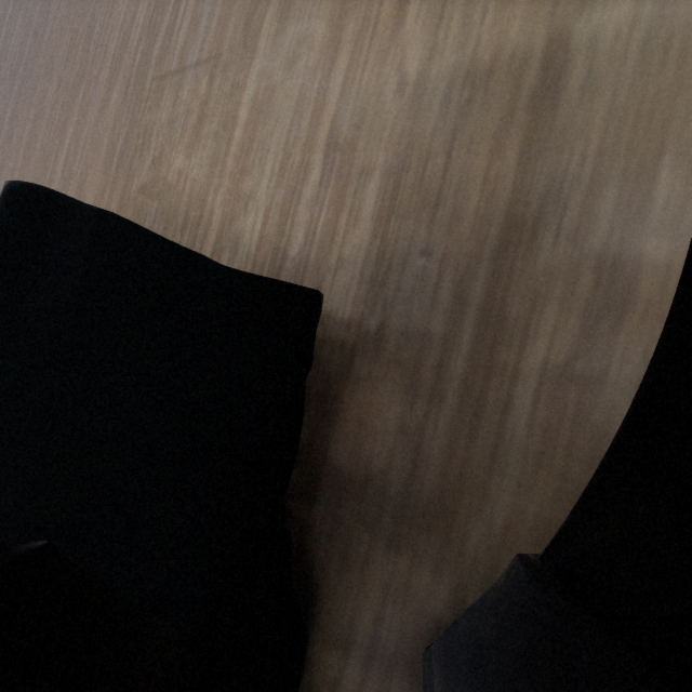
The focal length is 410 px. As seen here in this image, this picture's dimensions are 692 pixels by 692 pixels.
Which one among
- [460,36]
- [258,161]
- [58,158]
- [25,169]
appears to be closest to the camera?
[460,36]

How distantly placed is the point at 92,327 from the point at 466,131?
11.1 centimetres

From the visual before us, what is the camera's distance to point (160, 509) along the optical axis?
0.322ft

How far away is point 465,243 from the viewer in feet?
0.329

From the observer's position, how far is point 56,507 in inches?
4.18

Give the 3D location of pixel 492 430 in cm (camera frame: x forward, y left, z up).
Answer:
(9.1, -3.2, -1.9)

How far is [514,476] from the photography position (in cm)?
8.7

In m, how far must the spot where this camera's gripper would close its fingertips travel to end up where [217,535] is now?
0.028

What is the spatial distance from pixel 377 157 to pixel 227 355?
0.071 meters

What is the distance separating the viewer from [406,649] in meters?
0.093

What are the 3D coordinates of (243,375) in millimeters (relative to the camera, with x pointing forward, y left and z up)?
(93, 23, -7)

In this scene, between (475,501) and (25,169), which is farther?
(25,169)

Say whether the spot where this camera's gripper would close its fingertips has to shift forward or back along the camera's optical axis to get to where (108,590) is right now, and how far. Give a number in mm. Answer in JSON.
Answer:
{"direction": "back", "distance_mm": 33}

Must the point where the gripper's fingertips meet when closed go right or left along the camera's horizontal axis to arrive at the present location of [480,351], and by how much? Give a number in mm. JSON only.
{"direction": "right", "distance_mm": 38}

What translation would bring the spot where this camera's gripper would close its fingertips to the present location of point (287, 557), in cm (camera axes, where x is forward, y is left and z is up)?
(1.8, 0.8, 0.5)

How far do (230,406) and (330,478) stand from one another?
35mm

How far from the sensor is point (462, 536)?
3.57 inches

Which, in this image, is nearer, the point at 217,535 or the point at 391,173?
the point at 217,535

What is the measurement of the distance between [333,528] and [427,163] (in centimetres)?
9.9

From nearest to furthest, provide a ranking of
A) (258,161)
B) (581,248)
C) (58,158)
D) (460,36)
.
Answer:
(581,248)
(460,36)
(258,161)
(58,158)

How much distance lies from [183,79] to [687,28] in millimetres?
175

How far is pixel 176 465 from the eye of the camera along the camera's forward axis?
0.322 ft

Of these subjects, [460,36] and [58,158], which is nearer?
[460,36]

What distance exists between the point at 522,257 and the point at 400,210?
35 mm

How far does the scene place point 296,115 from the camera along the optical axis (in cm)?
13.8

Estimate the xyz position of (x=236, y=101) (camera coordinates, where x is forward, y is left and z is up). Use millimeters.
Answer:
(156, 41, 93)

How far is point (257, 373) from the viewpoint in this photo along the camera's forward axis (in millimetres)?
92
